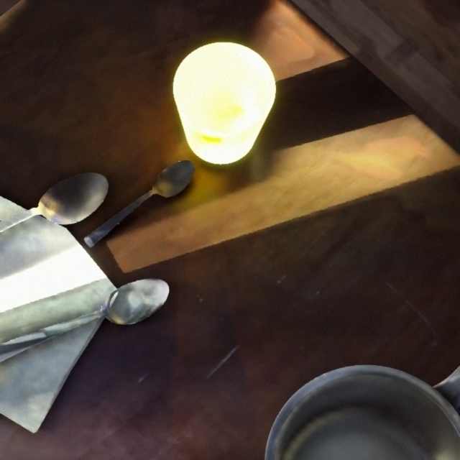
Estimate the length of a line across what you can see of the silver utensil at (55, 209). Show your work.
True span ≈ 3.1 cm
Endpoints: (46, 191), (62, 224)
Span in pixels = √((62 − 46)² + (224 − 191)²) = 37 px
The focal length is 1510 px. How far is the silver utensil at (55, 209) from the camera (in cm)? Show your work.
Distance = focal length × true span ÷ span in pixels = 1510 × 3.1 ÷ 37 = 126.5 cm
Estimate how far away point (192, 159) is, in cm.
126.8
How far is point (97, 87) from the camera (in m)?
1.289
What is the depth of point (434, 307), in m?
1.229
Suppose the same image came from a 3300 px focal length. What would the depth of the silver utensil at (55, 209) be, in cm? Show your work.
Distance = focal length × true span ÷ span in pixels = 3300 × 3.1 ÷ 37 = 276.5 cm
